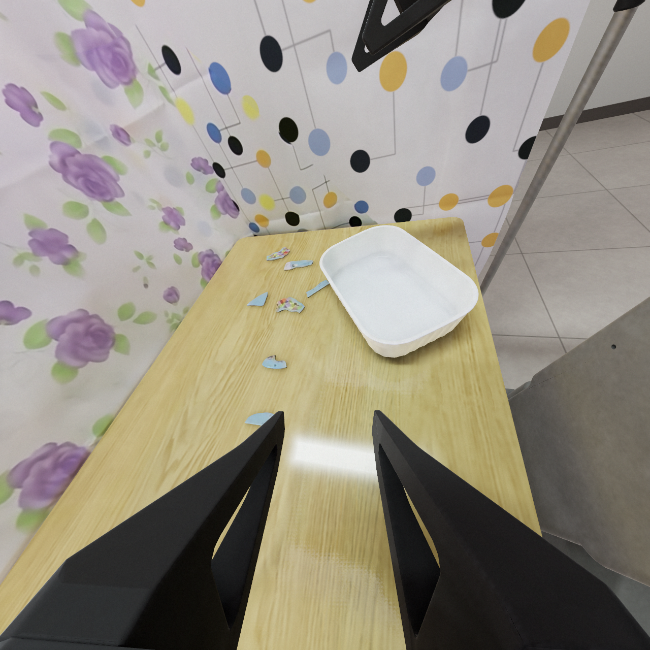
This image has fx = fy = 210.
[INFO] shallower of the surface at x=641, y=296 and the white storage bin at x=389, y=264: The white storage bin at x=389, y=264.
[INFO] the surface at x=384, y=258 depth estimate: 0.443 m.
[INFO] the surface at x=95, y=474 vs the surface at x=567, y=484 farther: The surface at x=95, y=474.
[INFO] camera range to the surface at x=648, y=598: 0.339 m.
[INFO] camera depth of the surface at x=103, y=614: 0.030 m.
